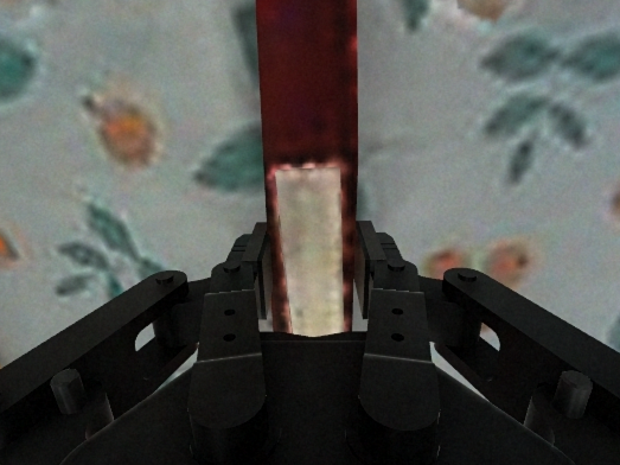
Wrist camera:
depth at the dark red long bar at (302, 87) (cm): 12.2
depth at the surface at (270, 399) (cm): 7.1
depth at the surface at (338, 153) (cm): 13.0
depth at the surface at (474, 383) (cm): 10.3
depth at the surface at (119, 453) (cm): 6.1
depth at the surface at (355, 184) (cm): 13.5
